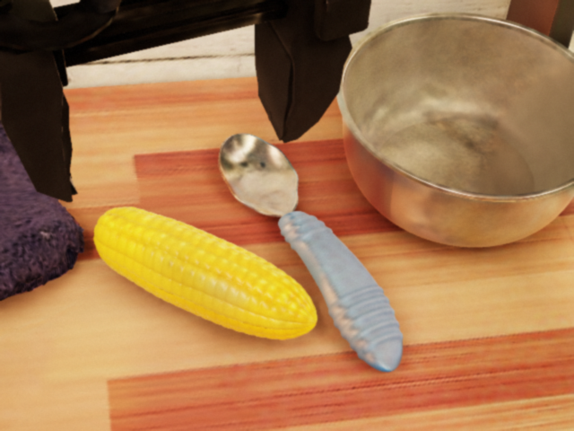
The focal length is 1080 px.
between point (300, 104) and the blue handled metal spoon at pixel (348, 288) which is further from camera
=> the blue handled metal spoon at pixel (348, 288)
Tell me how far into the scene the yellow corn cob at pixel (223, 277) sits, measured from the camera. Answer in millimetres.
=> 398 mm
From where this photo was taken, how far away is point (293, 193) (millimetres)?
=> 467 mm
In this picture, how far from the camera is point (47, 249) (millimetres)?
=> 416 mm
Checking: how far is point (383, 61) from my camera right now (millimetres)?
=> 491 mm
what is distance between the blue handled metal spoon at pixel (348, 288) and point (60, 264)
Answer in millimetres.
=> 115 mm
